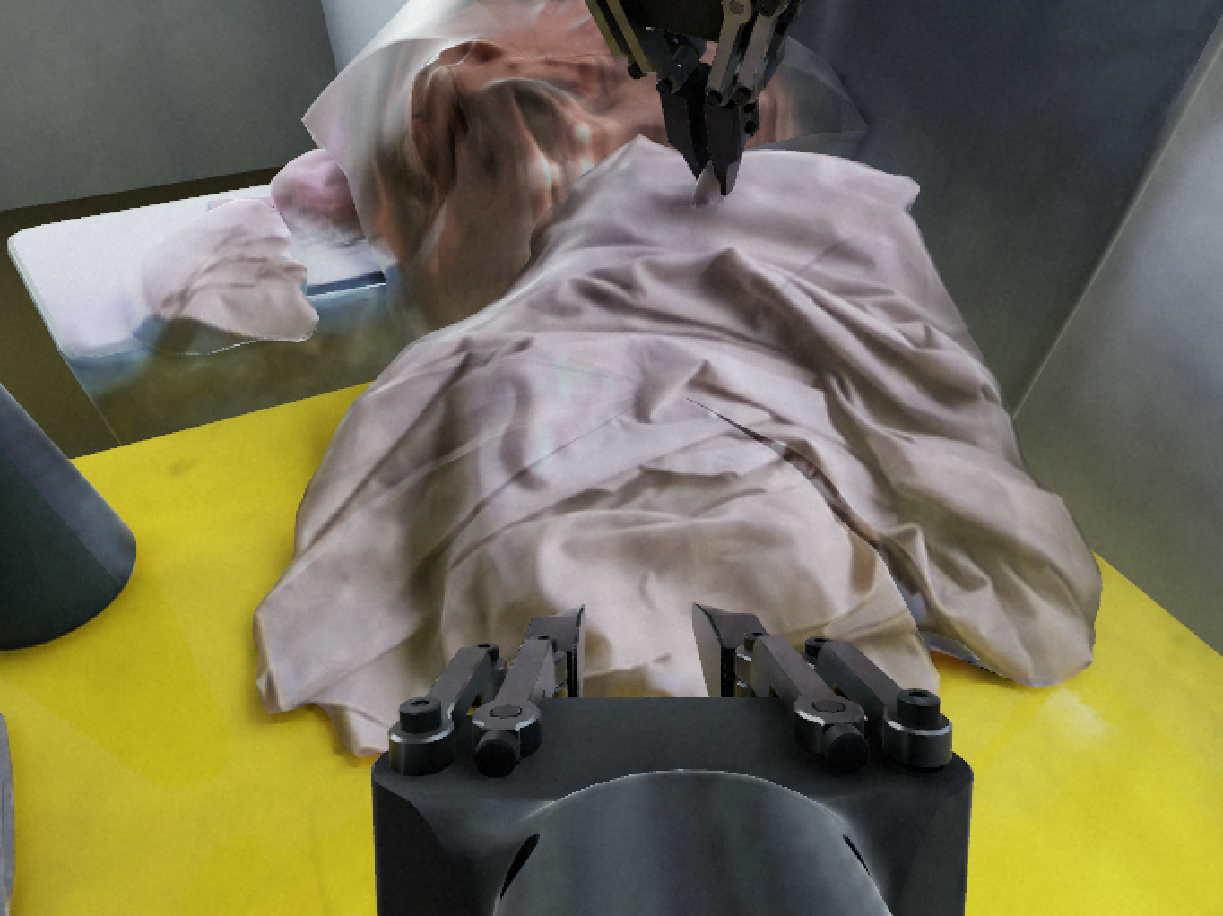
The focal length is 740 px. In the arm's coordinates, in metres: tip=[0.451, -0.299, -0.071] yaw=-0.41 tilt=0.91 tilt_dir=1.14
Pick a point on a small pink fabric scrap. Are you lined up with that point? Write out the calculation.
Small pink fabric scrap: pixel (207, 275)
Spot straight below the gripper: (634, 657)
Error right in the picture ≈ -0.247 m
Error up in the picture ≈ 0.273 m
Picture right, in the arm's axes = (cos(yaw), sin(yaw)) = (cos(-0.41), sin(-0.41)) = (0.917, -0.399)
Picture up, in the arm's axes = (-sin(yaw), cos(yaw)) = (0.399, 0.917)
Move = error right × picture right + error up × picture up = -0.247 × (0.917, -0.399) + 0.273 × (0.399, 0.917) = (-0.118, 0.349) m
Target = tip + move = (0.451, -0.299) + (-0.118, 0.349) = (0.333, 0.050) m
Distance to move = √((-0.118)² + 0.349²) = 0.368 m
Lined up (within 0.02 m)? 0.368 ≥ 0.02, so no
